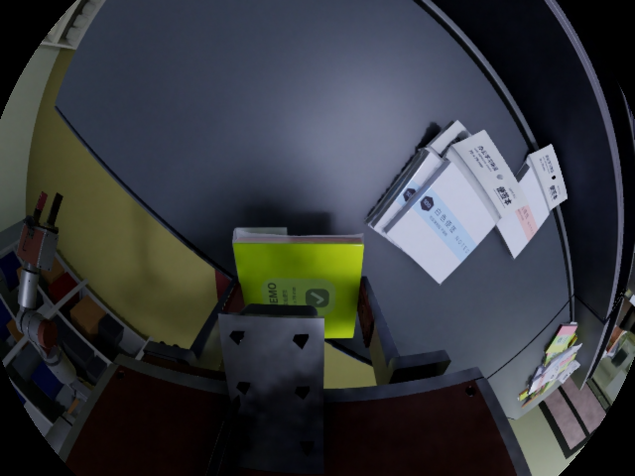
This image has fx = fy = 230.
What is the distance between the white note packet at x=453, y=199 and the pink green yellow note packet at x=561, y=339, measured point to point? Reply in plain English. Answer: ~533 mm
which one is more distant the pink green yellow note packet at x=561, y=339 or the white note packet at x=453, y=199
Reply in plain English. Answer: The pink green yellow note packet, it's more distant.
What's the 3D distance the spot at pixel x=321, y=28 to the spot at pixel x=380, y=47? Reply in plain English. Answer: Looks like 50 mm.
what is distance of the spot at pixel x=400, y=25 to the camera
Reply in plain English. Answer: Around 131 mm.
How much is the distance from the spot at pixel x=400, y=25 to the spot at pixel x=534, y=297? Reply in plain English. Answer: roughly 402 mm
